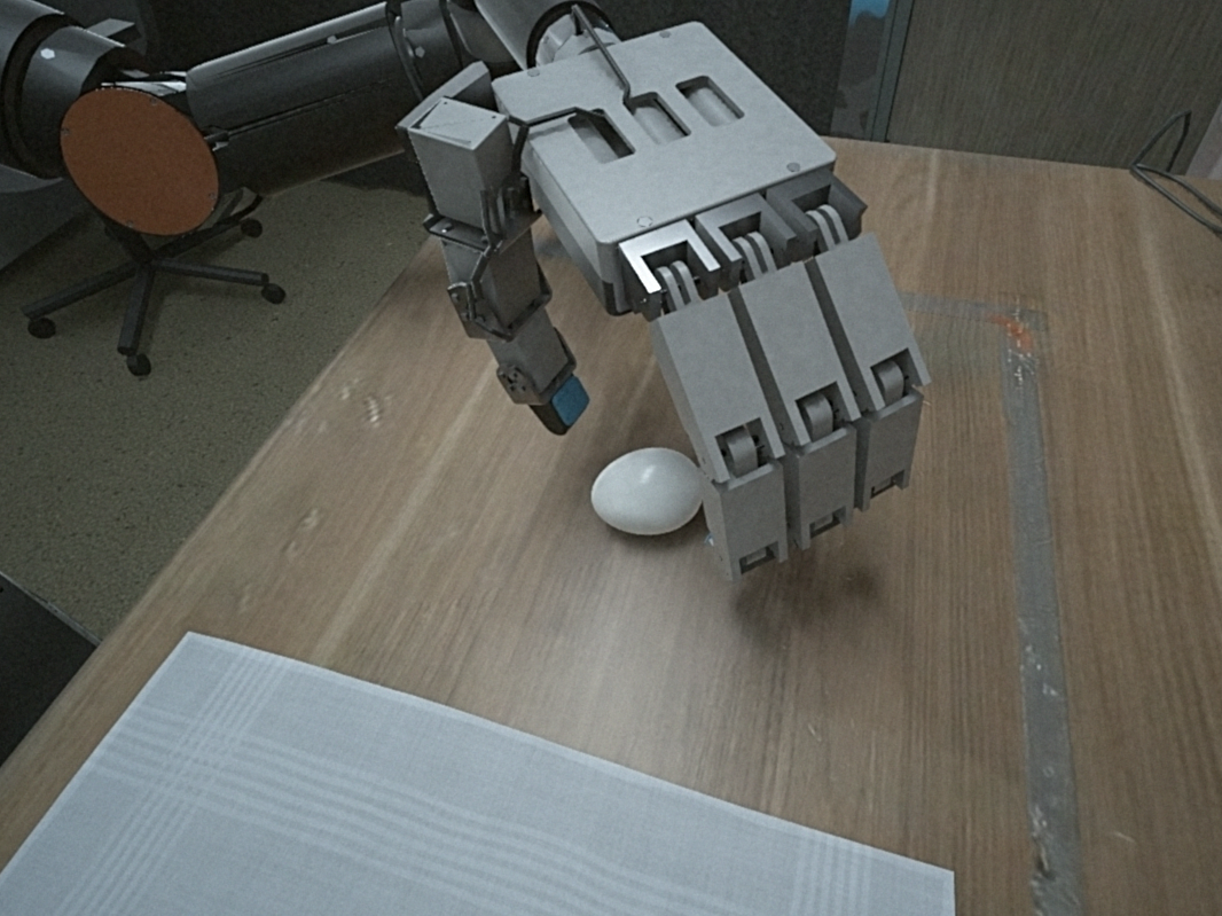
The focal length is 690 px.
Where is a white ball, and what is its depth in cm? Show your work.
Location: (649, 480)
Endpoints: (646, 448), (646, 534)
Size in pixels = 534 - 448 = 86 px
Physical size: about 4.6 cm
Depth = focal length * physical size / size in pixels = 690 * 4.6 / 86 = 36.9 cm
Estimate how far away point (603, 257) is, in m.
0.245
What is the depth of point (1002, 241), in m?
0.547
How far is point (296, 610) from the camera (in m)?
0.364
